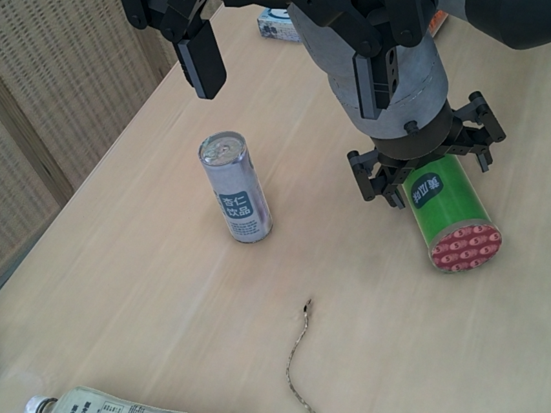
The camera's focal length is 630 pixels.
1. depth from camera for the spot at (104,26)
Use a full sentence.
Relative to the camera, the spot at (104,26) sits at a depth of 184.7 cm.
2. whether the spot at (418,372) is farther from the viewer than the spot at (539,146)
Reply YES or NO.
NO
3. Compute the depth of the spot at (287,248) in camera coordinates. Use a full sentence.
Along the camera's viewing axis, the spot at (287,248) is 72.6 cm out.
4. Depth reading at the spot at (335,256)? Use a full sentence.
In camera coordinates, the spot at (335,256) has a depth of 70.3 cm.
5. please estimate depth for the spot at (418,266)
Use a full sentence.
Measured from the camera, the spot at (418,266) is 67.1 cm away.
6. Compute the depth of the spot at (193,244) in camera coordinates. Use a full sentence.
The depth of the spot at (193,244) is 76.4 cm.
